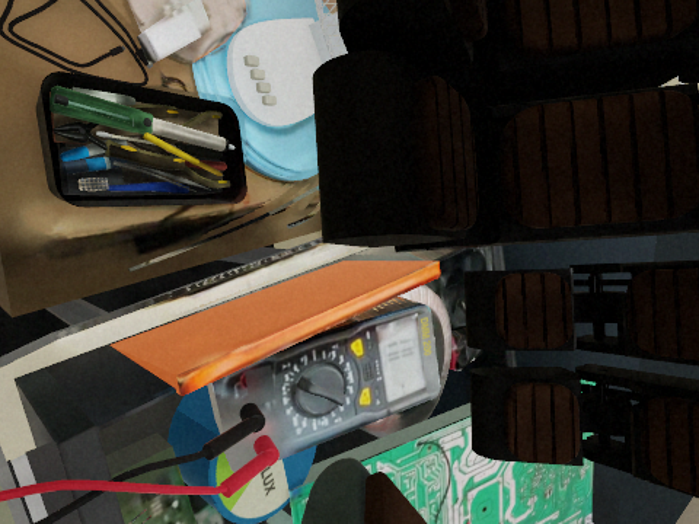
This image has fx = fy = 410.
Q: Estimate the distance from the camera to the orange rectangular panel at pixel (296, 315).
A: ~21.9cm
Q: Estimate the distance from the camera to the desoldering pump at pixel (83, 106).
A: ~33.9cm
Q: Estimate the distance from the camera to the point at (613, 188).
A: ~6.0cm
